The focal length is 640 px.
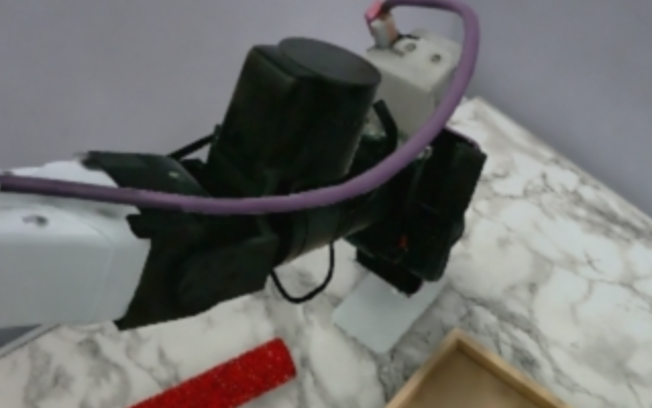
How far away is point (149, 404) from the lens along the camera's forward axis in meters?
0.53

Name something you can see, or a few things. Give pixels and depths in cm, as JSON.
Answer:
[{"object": "phone stand", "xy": [386, 313], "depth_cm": 60.5}]

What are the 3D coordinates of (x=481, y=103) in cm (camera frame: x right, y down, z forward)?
(20.0, -12.9, 80.4)

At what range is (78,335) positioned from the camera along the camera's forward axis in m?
0.63

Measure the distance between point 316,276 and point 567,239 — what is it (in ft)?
0.86

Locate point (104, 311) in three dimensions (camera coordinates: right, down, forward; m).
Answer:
(-0.095, 0.046, 0.290)

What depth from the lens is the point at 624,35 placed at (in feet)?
1.91

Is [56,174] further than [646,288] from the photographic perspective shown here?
No

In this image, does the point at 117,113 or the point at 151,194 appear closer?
the point at 151,194

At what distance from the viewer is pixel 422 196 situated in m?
0.54

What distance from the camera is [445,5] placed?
1.066 ft

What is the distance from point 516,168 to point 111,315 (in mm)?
541

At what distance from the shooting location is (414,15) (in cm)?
74.1

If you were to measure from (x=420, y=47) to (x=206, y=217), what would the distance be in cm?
18.0

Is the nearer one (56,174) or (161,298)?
(56,174)

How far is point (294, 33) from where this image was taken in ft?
2.16

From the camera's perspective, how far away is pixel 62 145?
23.14 inches

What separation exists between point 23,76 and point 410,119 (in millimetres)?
322
